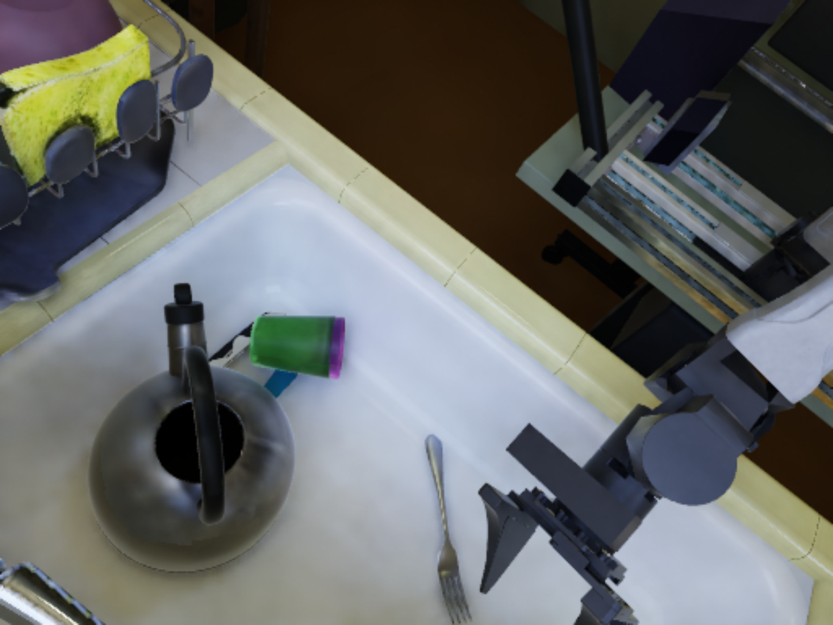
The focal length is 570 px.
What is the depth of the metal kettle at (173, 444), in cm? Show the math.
Actual size ≈ 17.7 cm
Endpoints: (115, 405), (278, 516)
Size in pixels = √((278 − 115)² + (516 − 405)²) = 197 px
Distance from the camera = focal length × actual size / size in pixels = 570 × 17.7 / 197 = 51.2 cm
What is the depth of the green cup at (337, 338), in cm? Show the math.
Actual size ≈ 7.2 cm
Endpoints: (334, 379), (340, 315)
Size in pixels = √((340 − 334)² + (379 − 315)²) = 64 px
Distance from the camera = focal length × actual size / size in pixels = 570 × 7.2 / 64 = 64.1 cm
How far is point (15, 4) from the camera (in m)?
0.45
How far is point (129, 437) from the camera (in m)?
0.48
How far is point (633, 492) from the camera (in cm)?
41.8
